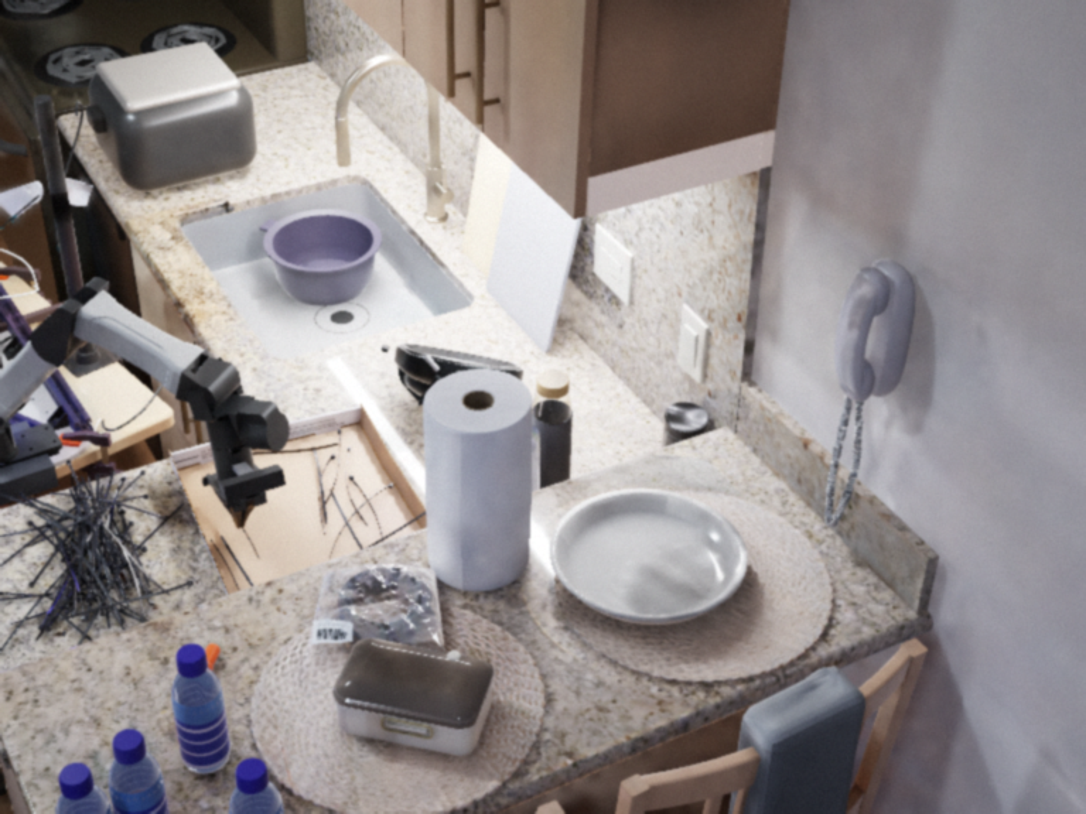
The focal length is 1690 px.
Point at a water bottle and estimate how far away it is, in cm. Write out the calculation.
Position in the image: (205, 738)
Opposite edges: (175, 724), (226, 717)
Size in pixels = √((226 − 175)² + (724 − 717)²) = 51 px
True size ≈ 6.1 cm
Distance = focal length × true size ÷ size in pixels = 1690 × 6.1 ÷ 51 = 202.1 cm
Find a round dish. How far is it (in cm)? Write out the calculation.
Position in the image: (621, 571)
Opposite edges: (550, 556), (748, 556)
Size in pixels = 748 − 550 = 198 px
True size ≈ 27.8 cm
Distance = focal length × true size ÷ size in pixels = 1690 × 27.8 ÷ 198 = 237.3 cm
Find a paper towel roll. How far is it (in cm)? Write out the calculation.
Position in the image: (492, 529)
Opposite edges: (477, 369), (477, 592)
Size in pixels = 592 − 369 = 223 px
True size ≈ 31.6 cm
Distance = focal length × true size ÷ size in pixels = 1690 × 31.6 ÷ 223 = 239.5 cm
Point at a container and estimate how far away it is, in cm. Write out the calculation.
Position in the image: (450, 720)
Opposite edges: (338, 678), (489, 709)
Size in pixels = √((489 − 338)² + (709 − 678)²) = 154 px
True size ≈ 19.5 cm
Distance = focal length × true size ÷ size in pixels = 1690 × 19.5 ÷ 154 = 214.0 cm
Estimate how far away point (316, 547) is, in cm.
260.0
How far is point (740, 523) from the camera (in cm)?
248.2
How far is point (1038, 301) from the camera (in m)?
1.967
